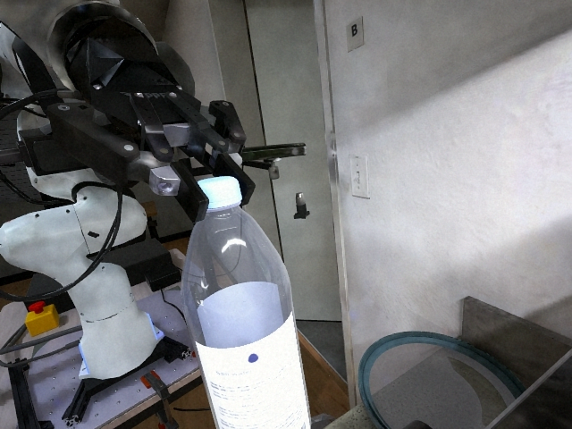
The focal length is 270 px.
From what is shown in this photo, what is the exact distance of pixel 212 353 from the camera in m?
0.179

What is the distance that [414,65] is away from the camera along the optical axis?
1.704ft

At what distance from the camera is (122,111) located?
7.49 inches

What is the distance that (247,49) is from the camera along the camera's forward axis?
148.4 cm

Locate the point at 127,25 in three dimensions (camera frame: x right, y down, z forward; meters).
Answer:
(-0.126, -0.150, 0.217)

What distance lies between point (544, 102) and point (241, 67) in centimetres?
142.2

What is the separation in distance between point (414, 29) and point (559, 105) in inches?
10.77

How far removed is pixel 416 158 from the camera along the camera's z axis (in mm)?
565

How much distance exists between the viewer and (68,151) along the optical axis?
17.4 cm

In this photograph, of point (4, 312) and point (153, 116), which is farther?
point (4, 312)

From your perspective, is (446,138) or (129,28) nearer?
(129,28)

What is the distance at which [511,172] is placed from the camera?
42.4cm

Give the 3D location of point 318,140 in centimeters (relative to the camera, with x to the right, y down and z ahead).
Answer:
(18.8, -42.5, 157.5)

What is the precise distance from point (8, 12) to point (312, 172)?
59.03 inches

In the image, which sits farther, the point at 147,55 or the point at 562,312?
the point at 562,312

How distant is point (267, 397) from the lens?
7.49 inches

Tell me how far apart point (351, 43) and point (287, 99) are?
954 millimetres
